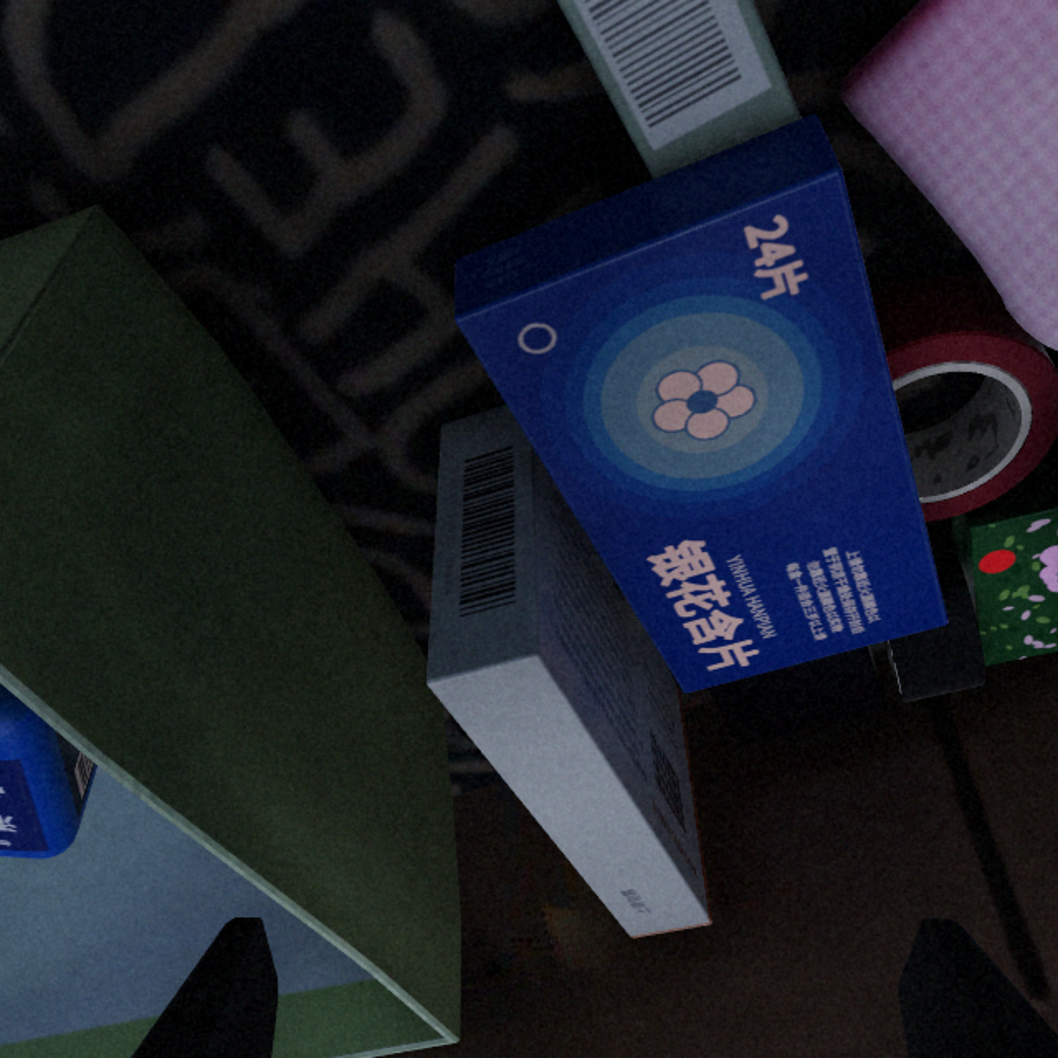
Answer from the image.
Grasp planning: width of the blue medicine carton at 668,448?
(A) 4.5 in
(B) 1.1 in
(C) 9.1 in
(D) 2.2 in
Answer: (D) 2.2 in
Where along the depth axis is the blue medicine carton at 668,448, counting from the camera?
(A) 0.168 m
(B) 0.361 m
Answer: (A) 0.168 m
